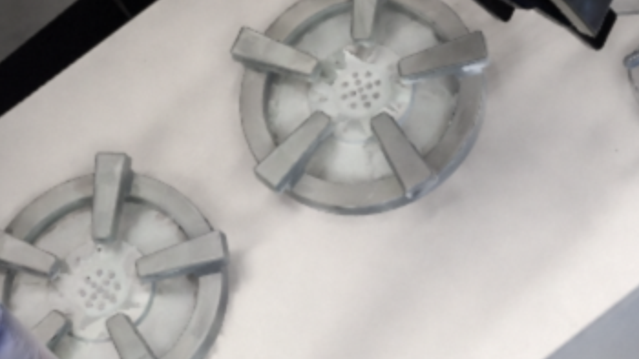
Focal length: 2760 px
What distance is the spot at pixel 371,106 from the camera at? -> 1.44 m.
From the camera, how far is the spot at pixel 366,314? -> 1.41 m.
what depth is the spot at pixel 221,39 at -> 1.49 m.
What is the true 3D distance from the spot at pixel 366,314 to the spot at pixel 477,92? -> 0.13 m.
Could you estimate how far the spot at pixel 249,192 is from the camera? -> 1.45 m.
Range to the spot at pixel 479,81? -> 1.43 m.
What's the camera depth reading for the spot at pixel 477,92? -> 1.43 m.
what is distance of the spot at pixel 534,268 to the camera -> 1.40 m.
